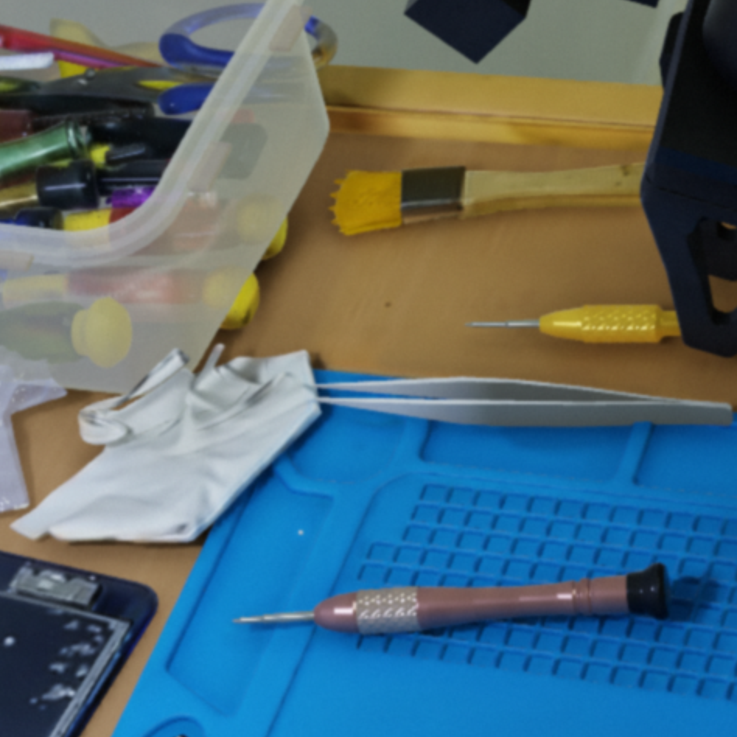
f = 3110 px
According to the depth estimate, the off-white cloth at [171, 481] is 87.0 cm from the camera.
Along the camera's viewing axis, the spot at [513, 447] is 86.7 cm out.
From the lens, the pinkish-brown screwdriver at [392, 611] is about 81.5 cm away.
